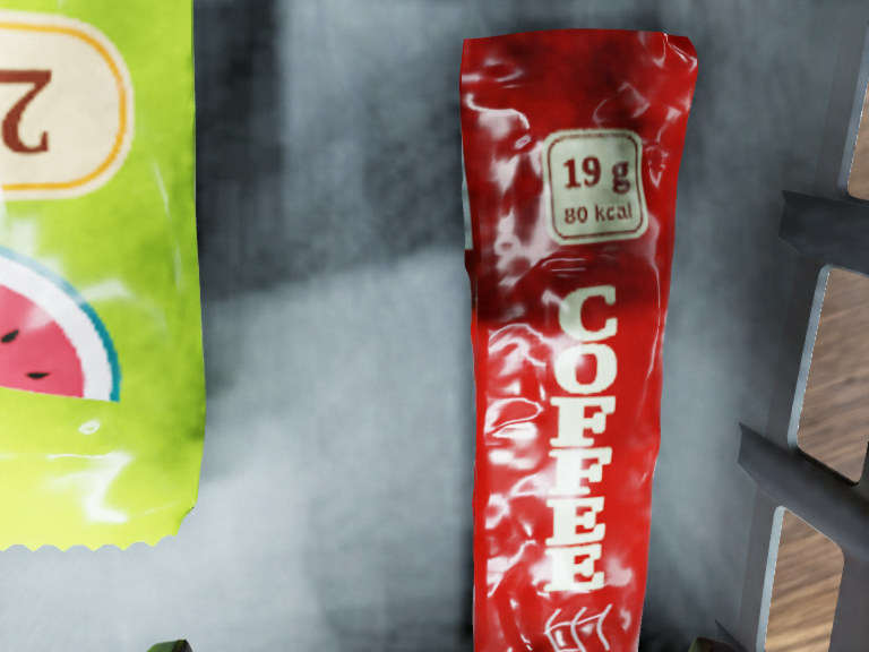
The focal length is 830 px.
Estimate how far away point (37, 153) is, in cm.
8.5
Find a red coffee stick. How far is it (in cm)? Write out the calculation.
Location: (544, 324)
Edges: (470, 340), (664, 340)
Apparent size = 664 - 470 = 194 px
True size ≈ 2.7 cm
Depth = focal length × true size / apparent size = 830 × 2.7 / 194 = 11.6 cm
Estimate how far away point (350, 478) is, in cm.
13.3
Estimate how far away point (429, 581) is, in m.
0.14
